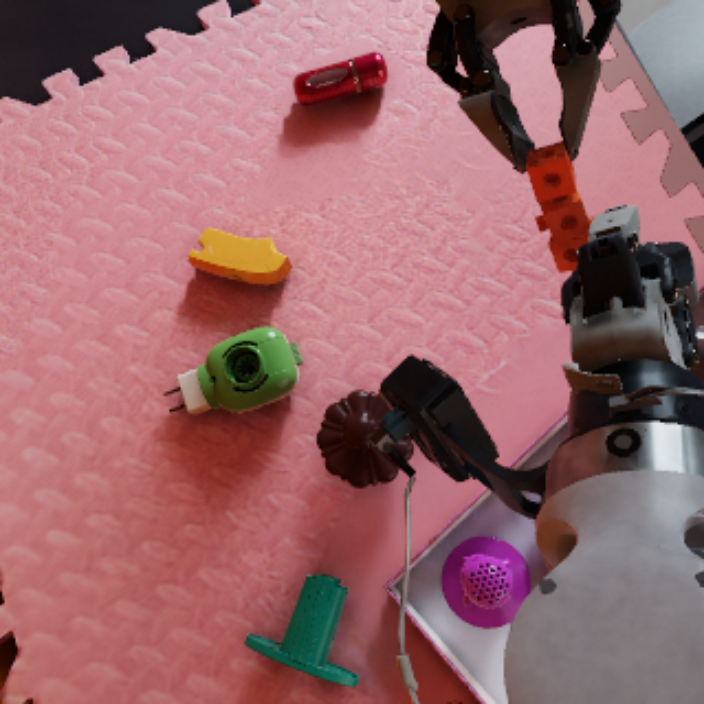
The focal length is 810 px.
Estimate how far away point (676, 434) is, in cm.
28.9
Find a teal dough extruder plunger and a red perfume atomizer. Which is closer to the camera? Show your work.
Teal dough extruder plunger: at (302, 650), depth ≈ 50.1 cm
Red perfume atomizer: at (322, 78), depth ≈ 61.7 cm
Compare the depths: 50.1 < 61.7
Closer: teal dough extruder plunger
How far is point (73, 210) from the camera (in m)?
0.641
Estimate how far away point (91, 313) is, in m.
0.617
